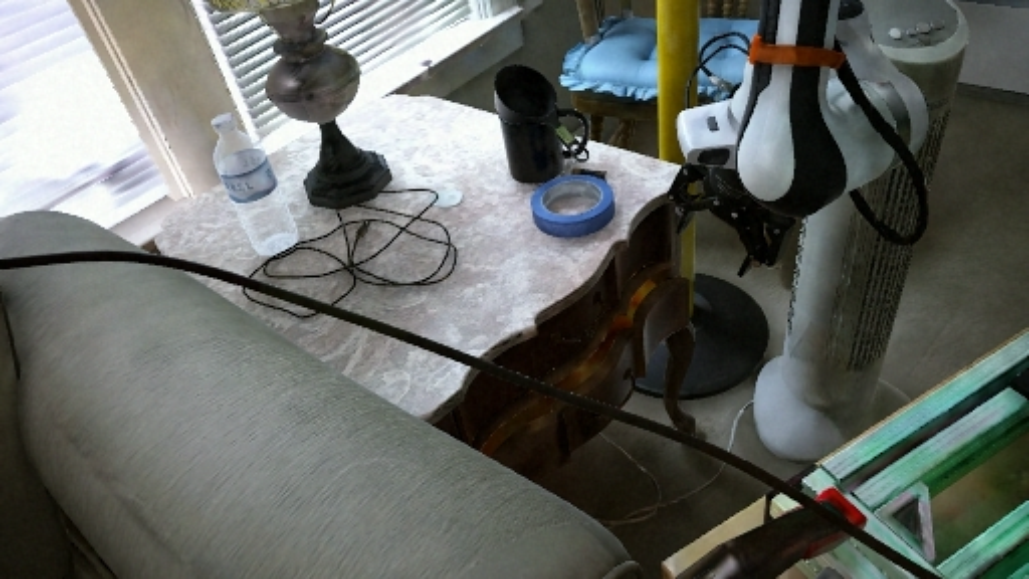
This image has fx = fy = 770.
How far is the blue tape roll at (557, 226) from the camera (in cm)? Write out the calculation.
Actual size ≈ 10.9 cm
Edges: (530, 206), (614, 206)
Size in pixels = 614 − 530 = 84 px
Distance = focal length × actual size ÷ size in pixels = 770 × 10.9 ÷ 84 = 99.9 cm
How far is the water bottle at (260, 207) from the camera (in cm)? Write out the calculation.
Actual size ≈ 17.0 cm
Edges: (229, 133), (279, 250)
Size in pixels = √((279 − 229)² + (250 − 133)²) = 127 px
Distance = focal length × actual size ÷ size in pixels = 770 × 17.0 ÷ 127 = 103.1 cm
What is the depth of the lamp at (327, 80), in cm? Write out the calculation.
Actual size ≈ 12.3 cm
Edges: (277, 106), (359, 64)
Size in pixels = √((359 − 277)² + (106 − 64)²) = 92 px
Distance = focal length × actual size ÷ size in pixels = 770 × 12.3 ÷ 92 = 102.9 cm
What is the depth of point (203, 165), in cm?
129.6
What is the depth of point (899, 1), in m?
0.947
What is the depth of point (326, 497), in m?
0.564
